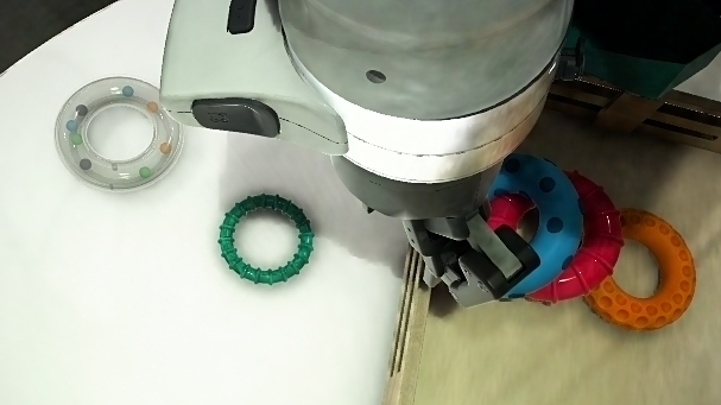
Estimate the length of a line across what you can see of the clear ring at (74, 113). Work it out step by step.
Physical size ~ 8.2 cm
Edge pixels: (84, 82), (148, 185)
Apparent size = sqrt((148 - 84)**2 + (185 - 82)**2) = 121 px
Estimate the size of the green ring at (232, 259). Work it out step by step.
Physical size ~ 6.1 cm
Edge pixels: (231, 208), (300, 269)
Apparent size = sqrt((300 - 231)**2 + (269 - 208)**2) = 92 px
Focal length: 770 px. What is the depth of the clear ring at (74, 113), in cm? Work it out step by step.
Depth = focal length * physical size / apparent size = 770 * 8.2 / 121 = 52.2 cm
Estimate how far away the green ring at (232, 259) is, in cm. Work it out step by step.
Depth = focal length * physical size / apparent size = 770 * 6.1 / 92 = 51.1 cm
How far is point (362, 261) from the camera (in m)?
0.52
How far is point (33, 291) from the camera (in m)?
0.48
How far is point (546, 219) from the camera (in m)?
0.47
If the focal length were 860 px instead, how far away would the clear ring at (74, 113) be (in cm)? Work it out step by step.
Depth = focal length * physical size / apparent size = 860 * 8.2 / 121 = 58.3 cm
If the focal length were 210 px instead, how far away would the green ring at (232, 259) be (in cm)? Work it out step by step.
Depth = focal length * physical size / apparent size = 210 * 6.1 / 92 = 13.9 cm
